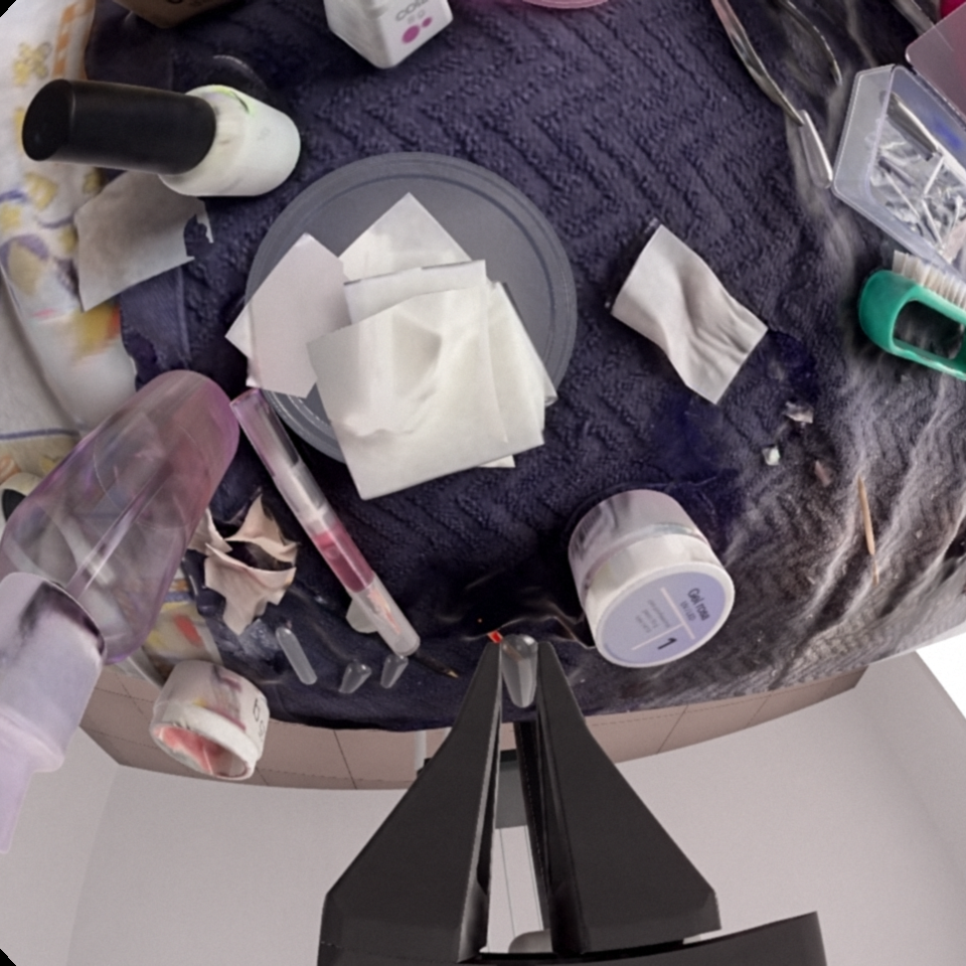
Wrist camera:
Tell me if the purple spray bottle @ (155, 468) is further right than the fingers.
No
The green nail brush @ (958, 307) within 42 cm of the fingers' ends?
Yes
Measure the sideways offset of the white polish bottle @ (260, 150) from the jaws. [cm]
Left: 6.0 cm
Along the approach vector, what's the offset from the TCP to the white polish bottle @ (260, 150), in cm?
4.0 cm
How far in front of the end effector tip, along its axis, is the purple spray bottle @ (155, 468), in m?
0.005 m
